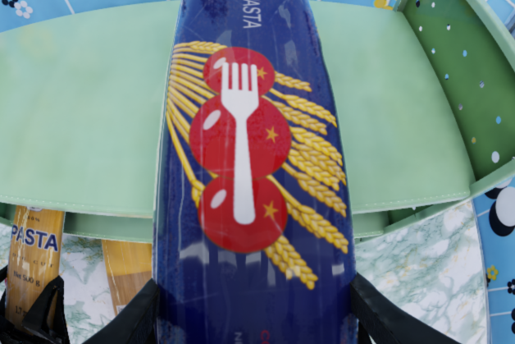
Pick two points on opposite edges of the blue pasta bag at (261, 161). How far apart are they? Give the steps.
Actual size ~ 6.8 cm
Edge pixels: (156, 161), (346, 161)
Size in pixels = 346 - 156 = 190 px
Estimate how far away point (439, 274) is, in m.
0.369
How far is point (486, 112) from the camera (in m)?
0.149
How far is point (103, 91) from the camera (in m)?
0.183
